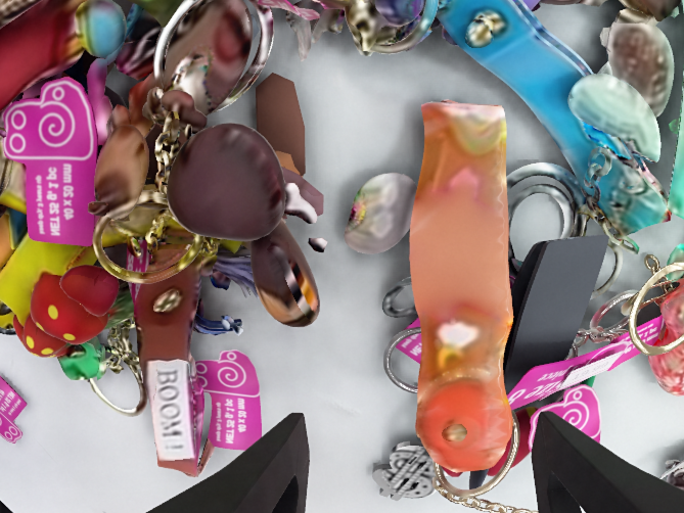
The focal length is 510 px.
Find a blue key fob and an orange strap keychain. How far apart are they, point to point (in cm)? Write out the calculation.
Blue key fob: pixel (529, 56), depth ~ 11.4 cm
Orange strap keychain: pixel (448, 412), depth ~ 13.7 cm
Difference in the image plane ~ 9.3 cm
Depth difference = 13.7 - 11.4 = 2.3 cm
Straight-line distance = sqrt(difference in the image plane**2 + depth difference**2) = sqrt(9.3**2 + 2.3**2) = 9.6 cm
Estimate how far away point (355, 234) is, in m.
0.15
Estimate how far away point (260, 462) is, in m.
0.08
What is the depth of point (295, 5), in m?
0.13
